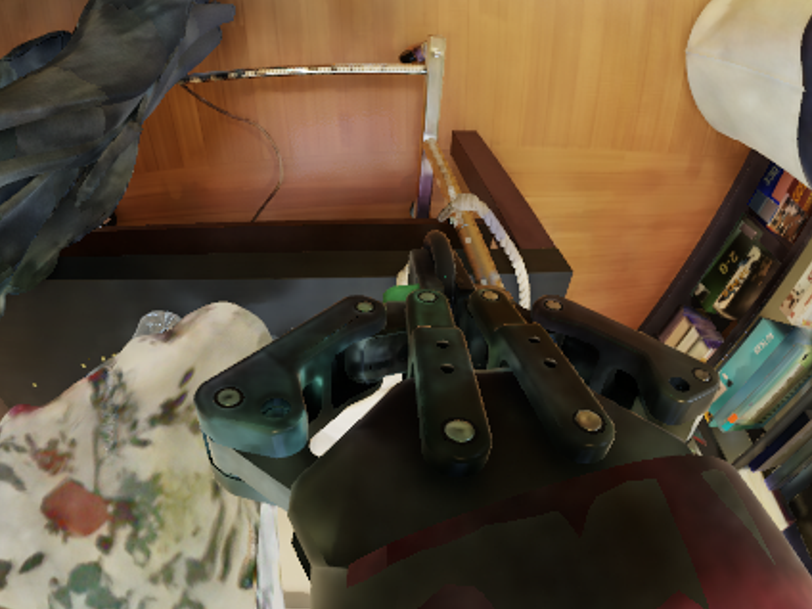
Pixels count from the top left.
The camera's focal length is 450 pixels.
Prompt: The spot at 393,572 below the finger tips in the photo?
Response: yes

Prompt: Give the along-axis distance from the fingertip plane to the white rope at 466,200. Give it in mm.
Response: 235 mm

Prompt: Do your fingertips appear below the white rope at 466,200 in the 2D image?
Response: yes

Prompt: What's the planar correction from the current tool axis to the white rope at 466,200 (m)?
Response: right: 0.077 m, then down: 0.038 m

